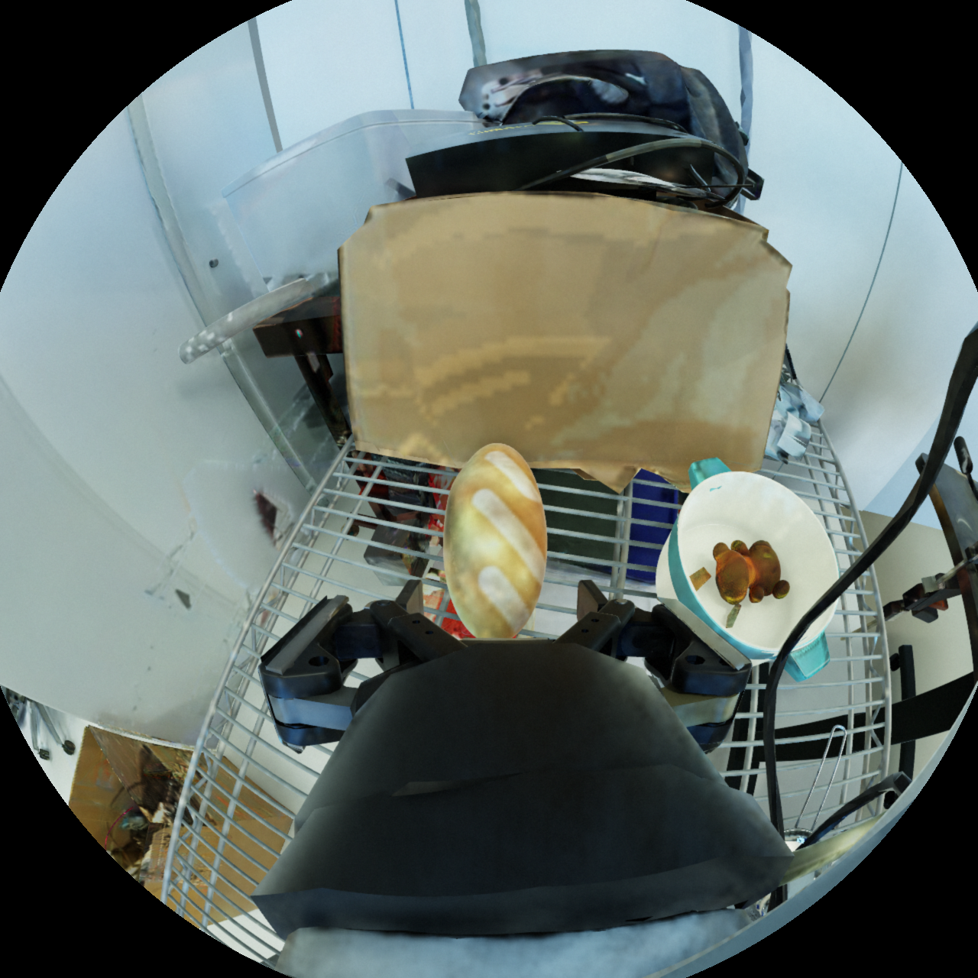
With respect to the fingers, the cardboard box at (429, 305) is located on the left.
The pale blue crumpled material at (802, 406) lies ahead of the gripper tips, along the gripper axis, by 0.126 metres.
You point straight at the pale blue crumpled material at (802, 406) after moving 0.363 metres right and 0.147 metres up.
To center on point (463, 452), the arm must translate left.
For alignment with point (786, 409), the direction of travel is right.
To aim the arm at point (585, 361), jog it 0.065 metres right and 0.146 metres up.
Per the wrist feed, pointing the jaws at point (463, 452) needs a move up.
In camera coordinates, the cardboard box at (429, 305) has a depth of 0.257 metres.
